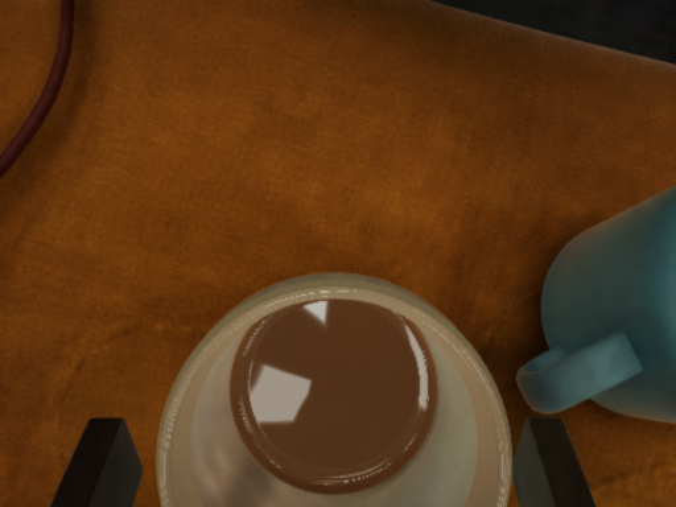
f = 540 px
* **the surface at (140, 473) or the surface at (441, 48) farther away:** surface at (441, 48)
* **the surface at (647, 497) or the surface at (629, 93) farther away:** surface at (629, 93)
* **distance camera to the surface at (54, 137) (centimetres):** 24.1
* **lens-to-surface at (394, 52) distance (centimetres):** 25.8
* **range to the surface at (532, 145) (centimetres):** 24.9
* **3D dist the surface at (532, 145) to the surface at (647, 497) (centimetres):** 15.6
